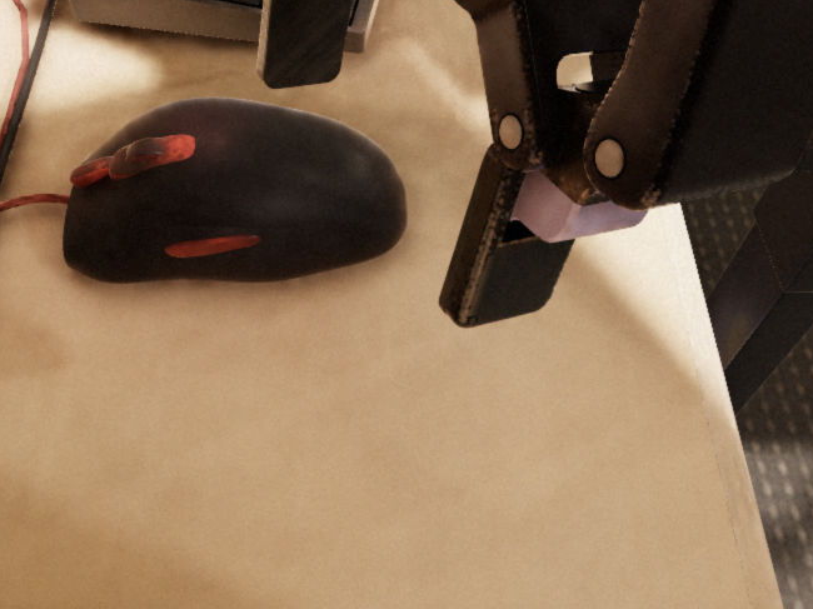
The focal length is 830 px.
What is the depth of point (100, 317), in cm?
28.1
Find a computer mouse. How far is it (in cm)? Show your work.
Pixel: (277, 200)
Edges: (71, 190), (405, 187)
Apparent size = √((405 − 71)² + (190 − 187)²) = 334 px
True size ≈ 11.6 cm
Distance from the camera = focal length × true size / apparent size = 830 × 11.6 / 334 = 28.8 cm
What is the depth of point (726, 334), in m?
0.801
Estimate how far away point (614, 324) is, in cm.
26.9
